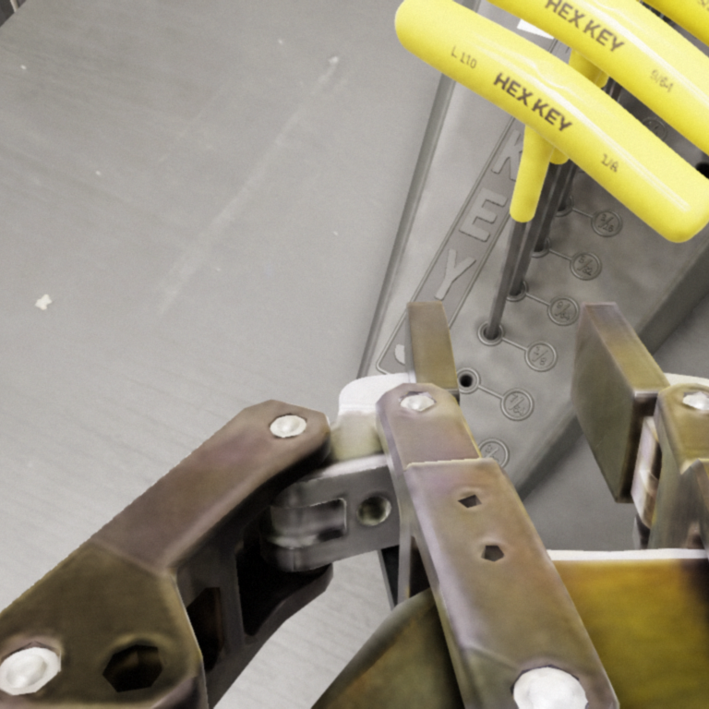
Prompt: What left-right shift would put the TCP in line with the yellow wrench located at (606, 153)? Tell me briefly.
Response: 2 centimeters right, more or less.

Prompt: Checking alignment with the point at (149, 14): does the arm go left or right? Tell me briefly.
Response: Hmm, left.

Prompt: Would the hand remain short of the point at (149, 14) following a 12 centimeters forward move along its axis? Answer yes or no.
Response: Yes

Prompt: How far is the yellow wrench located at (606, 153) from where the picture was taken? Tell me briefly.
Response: Depth: 16 centimeters.

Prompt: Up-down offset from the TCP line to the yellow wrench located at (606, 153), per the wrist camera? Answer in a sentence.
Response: Jog 4 centimeters up.

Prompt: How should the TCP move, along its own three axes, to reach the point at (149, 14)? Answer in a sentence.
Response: Move the gripper 11 centimeters left, 4 centimeters up and 22 centimeters forward.

